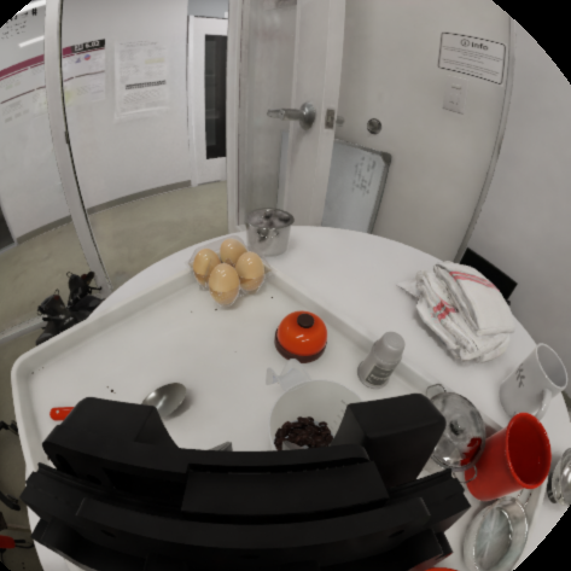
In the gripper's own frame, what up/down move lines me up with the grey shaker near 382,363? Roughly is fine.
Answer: Shift 2 centimeters down.
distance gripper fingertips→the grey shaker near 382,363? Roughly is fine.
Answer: Something like 18 centimeters.
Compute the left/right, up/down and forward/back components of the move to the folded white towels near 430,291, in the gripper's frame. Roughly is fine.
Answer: It's 28 centimeters right, 3 centimeters up and 23 centimeters forward in the gripper's frame.
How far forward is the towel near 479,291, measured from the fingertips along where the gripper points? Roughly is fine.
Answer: Roughly 19 centimeters ahead of the tips.
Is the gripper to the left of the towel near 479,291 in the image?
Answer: Yes.
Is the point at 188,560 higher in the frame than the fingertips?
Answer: No.
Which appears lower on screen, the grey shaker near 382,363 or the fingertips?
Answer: The fingertips are lower in the image.
